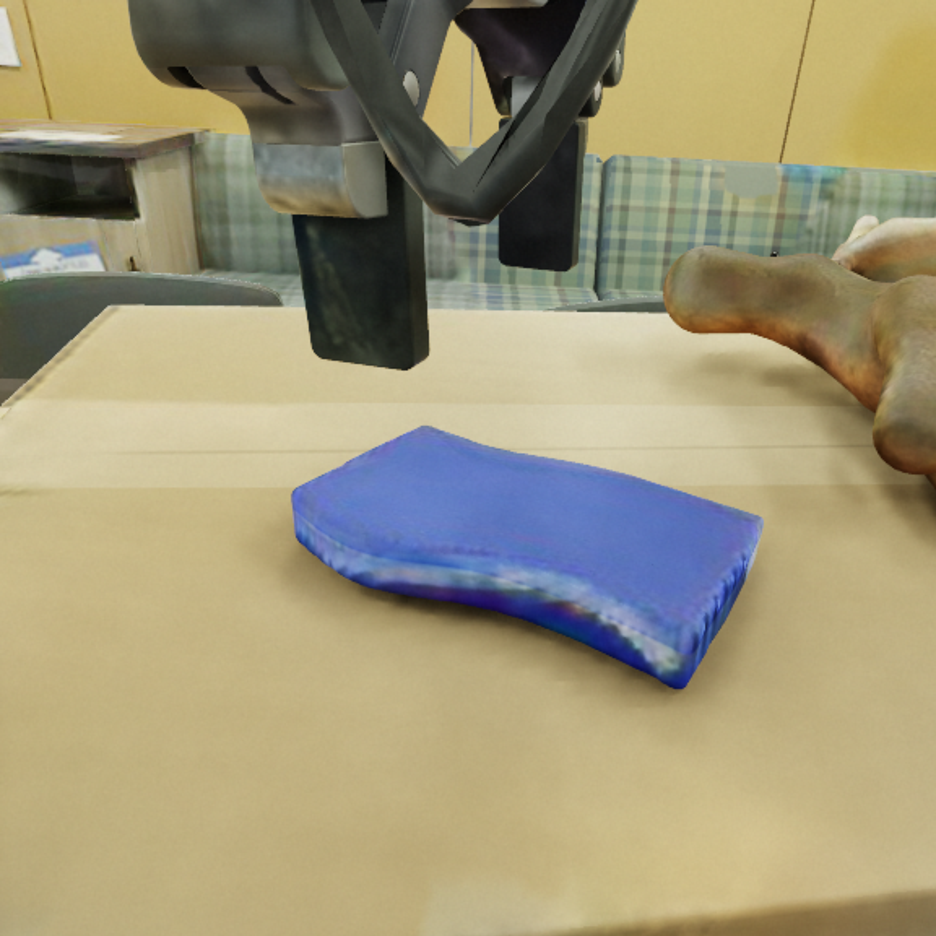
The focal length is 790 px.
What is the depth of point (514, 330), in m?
0.40
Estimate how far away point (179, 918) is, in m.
0.12
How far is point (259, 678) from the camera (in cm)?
17.3
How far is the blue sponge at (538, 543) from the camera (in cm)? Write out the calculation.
True size ≈ 11.5 cm
Edge pixels: (325, 473), (732, 607)
Size in the image = √((732 − 325)² + (607 − 473)²) = 428 px
Depth = focal length × true size ÷ size in the image = 790 × 11.5 ÷ 428 = 21.2 cm
